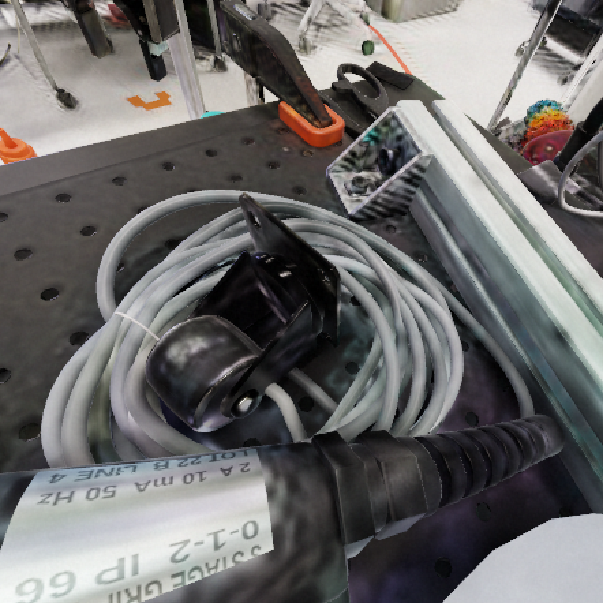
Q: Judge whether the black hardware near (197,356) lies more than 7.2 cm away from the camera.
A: yep
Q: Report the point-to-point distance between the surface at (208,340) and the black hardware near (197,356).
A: 0.6 cm
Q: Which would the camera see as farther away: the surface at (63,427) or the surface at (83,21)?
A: the surface at (83,21)
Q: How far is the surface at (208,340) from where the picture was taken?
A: 10.0 cm
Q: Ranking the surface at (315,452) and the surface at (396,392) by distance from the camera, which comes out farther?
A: the surface at (396,392)
